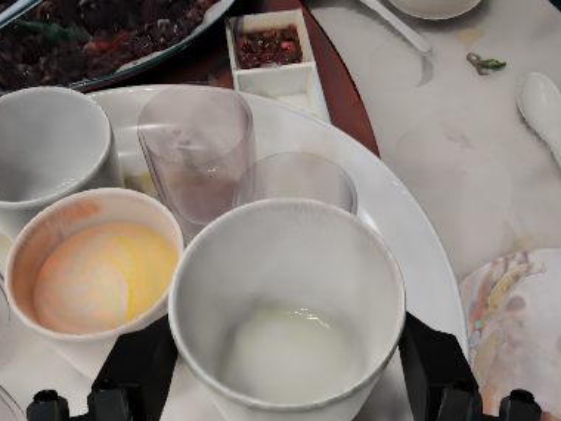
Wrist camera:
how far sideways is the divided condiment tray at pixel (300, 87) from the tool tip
0.003m right
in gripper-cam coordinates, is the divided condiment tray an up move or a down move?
up
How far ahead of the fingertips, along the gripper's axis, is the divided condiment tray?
0.323m
